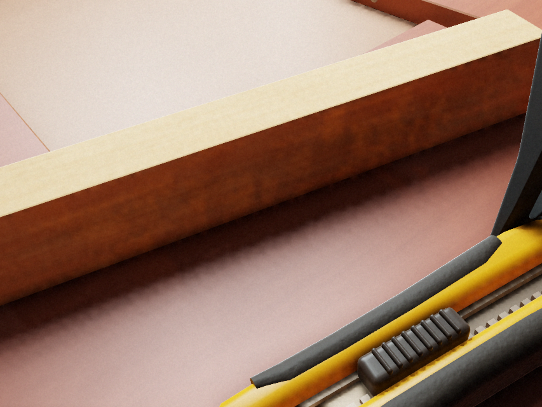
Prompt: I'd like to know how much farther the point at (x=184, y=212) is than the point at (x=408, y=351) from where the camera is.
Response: Roughly 5.8 centimetres.

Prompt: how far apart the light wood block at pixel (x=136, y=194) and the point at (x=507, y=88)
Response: Best guess: 16.0 centimetres.

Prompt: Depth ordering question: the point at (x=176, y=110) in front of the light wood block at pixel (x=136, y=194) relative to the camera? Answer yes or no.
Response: No.

